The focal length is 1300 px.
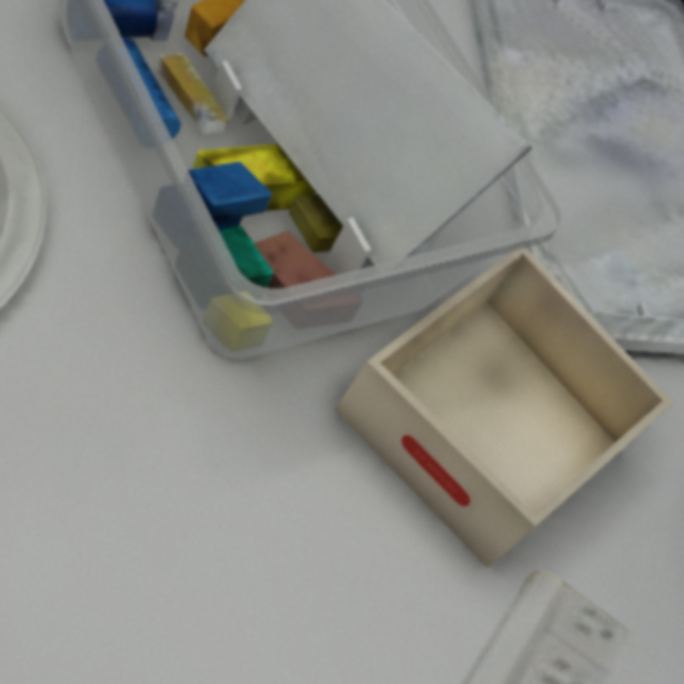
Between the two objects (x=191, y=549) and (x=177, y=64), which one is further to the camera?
(x=177, y=64)

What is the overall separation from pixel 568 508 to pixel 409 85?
26.8cm

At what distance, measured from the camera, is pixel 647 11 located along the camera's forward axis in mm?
1029

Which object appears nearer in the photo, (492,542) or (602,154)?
(492,542)

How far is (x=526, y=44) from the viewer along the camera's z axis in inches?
38.34

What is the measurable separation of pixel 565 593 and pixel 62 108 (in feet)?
1.408

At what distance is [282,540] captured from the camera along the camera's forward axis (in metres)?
0.715

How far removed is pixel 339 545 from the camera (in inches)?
28.48

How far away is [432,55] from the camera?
0.769 meters

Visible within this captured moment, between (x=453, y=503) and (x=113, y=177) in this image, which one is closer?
(x=453, y=503)

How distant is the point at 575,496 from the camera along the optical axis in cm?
78.6

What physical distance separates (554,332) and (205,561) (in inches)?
10.29

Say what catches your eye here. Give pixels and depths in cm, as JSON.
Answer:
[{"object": "yellow-tan bar", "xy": [205, 111], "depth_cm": 83.7}, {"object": "small wooden crate", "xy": [550, 392], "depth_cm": 81.5}, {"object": "white sheet", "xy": [314, 50], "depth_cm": 81.1}]

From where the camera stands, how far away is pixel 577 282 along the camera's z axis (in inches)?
33.89

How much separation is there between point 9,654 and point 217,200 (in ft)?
0.924

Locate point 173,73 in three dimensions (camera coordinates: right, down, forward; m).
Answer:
(-0.110, -0.176, 0.847)

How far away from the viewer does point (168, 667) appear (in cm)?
66.0

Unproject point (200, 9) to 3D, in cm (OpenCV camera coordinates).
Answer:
(-9.4, -22.0, 85.8)
